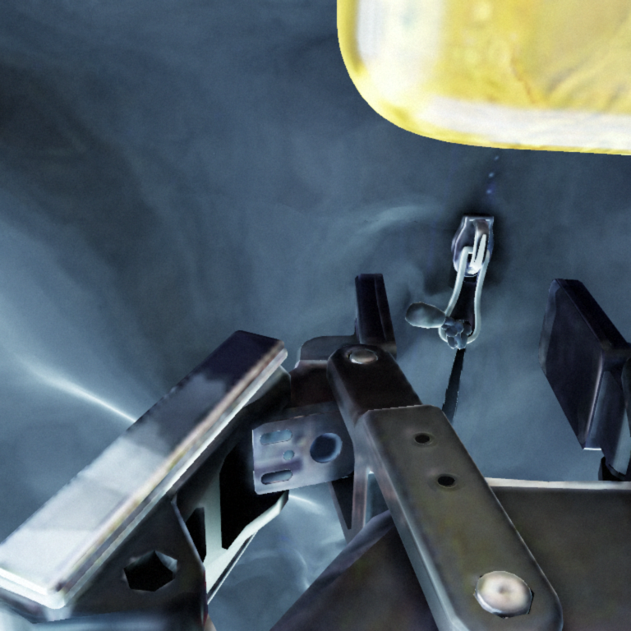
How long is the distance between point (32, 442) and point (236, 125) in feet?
0.368

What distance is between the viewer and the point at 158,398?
0.585 feet

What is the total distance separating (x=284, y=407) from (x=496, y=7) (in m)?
0.070

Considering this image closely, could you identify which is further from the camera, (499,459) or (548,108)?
(499,459)

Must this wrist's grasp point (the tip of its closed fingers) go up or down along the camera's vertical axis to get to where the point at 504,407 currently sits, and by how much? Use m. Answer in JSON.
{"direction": "down", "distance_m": 0.027}

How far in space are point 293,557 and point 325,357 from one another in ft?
0.442

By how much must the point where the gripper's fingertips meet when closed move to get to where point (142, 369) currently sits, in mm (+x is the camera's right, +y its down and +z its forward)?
(-77, 14, 3)

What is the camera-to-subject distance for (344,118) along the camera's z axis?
5.96 inches

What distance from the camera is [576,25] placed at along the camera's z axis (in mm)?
78

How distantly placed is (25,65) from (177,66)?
0.031 meters

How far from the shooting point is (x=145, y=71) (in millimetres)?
157

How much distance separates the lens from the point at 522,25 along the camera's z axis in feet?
0.254

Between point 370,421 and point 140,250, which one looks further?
point 140,250

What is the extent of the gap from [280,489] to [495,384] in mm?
89

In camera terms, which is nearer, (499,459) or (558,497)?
(558,497)

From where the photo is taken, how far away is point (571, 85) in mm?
81

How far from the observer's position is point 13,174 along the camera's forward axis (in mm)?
145

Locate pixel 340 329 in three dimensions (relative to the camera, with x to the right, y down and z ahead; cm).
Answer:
(0.7, 0.4, 19.5)

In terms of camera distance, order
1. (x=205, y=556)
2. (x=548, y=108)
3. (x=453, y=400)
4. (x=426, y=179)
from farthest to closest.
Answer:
(x=453, y=400)
(x=426, y=179)
(x=205, y=556)
(x=548, y=108)

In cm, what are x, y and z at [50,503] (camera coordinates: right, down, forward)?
(-3.1, 2.2, 8.5)

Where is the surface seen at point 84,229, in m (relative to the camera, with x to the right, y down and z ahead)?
(-0.051, -0.019, 0.156)

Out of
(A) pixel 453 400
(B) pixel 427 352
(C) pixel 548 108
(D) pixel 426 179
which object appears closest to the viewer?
(C) pixel 548 108

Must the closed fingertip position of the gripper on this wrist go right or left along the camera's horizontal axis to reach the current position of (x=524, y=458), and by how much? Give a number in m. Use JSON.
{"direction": "right", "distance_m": 0.028}

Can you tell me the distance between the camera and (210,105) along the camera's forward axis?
0.531 ft

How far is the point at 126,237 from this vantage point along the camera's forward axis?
0.164 m

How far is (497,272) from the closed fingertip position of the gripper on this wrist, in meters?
0.013
